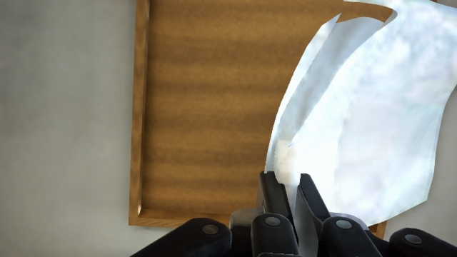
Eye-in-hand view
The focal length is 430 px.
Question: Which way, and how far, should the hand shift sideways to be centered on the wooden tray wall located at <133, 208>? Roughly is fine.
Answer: 4 in to the left

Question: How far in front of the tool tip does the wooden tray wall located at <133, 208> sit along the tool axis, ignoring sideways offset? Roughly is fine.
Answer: 7 in

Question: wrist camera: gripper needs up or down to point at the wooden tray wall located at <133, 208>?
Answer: down

